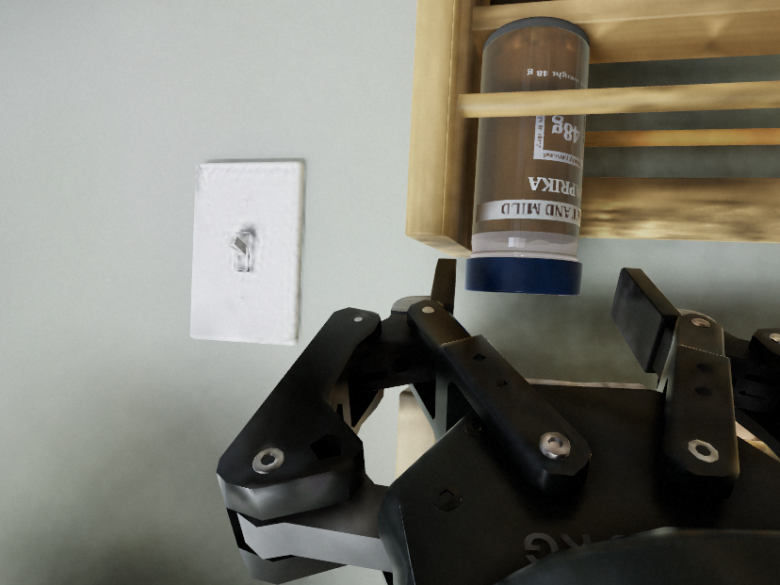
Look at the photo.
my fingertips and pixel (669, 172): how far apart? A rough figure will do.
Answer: Roughly 0.11 m.
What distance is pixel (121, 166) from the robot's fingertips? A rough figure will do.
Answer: That's about 0.29 m.
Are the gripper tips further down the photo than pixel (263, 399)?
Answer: No.
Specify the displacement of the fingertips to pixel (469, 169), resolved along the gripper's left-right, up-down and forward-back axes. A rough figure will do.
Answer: Go 0.03 m left, 0.04 m up and 0.03 m forward.
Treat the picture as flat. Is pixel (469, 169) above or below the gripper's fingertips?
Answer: In the picture, pixel (469, 169) is above the gripper's fingertips.
